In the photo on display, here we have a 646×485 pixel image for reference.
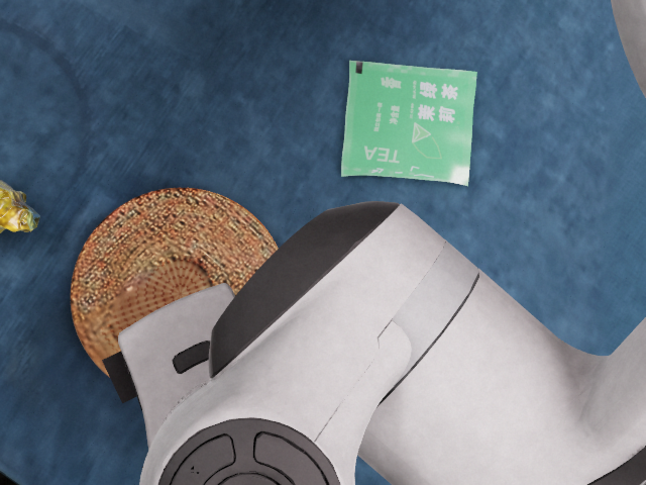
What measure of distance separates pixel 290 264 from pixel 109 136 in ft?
1.23

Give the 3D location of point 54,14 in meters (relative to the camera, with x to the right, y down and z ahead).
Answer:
(-0.198, -0.167, 0.752)

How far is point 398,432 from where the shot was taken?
40.7cm

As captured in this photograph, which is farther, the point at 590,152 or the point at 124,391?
the point at 590,152

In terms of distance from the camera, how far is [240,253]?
74.5 cm

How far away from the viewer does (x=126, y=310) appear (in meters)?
0.73

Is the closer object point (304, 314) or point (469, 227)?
point (304, 314)

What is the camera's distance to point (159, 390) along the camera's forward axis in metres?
0.50

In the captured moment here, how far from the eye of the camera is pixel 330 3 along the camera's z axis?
0.77m

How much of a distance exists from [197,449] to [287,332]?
0.196ft

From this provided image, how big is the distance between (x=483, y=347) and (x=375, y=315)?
0.152 ft

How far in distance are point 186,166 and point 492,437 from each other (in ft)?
1.35

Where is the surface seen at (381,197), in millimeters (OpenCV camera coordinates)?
(43, -34, 763)

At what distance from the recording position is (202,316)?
0.51 m

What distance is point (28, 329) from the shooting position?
2.398 feet

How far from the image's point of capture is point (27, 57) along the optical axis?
29.44 inches

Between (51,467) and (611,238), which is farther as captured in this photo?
(611,238)

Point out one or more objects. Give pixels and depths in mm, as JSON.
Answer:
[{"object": "green sachet", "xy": [380, 138], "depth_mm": 762}]
